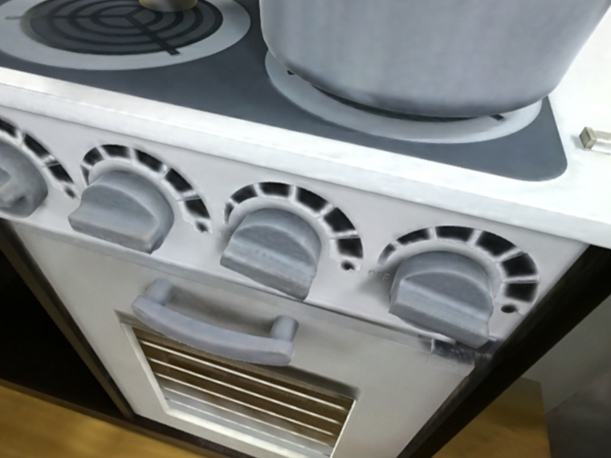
What's the 3D distance the hob knob seen at <147, 226> to the spot at <490, 99>?
(a) 0.089 metres
(b) 0.141 metres
Answer: (b) 0.141 metres
What's the 3D distance the spot at <226, 314> to the spot at <391, 45>?
(a) 0.052 metres
(b) 0.097 metres
(c) 0.182 metres
(d) 0.028 metres
Answer: (c) 0.182 metres
What's the 3D distance the spot at <320, 347> to the spot at <37, 190>?
(a) 0.172 metres
(b) 0.080 metres
Answer: (a) 0.172 metres
What's the 3D distance the spot at <433, 101> to the spot at <406, 92>?
(a) 0.009 metres
(b) 0.019 metres
Answer: (a) 0.009 metres
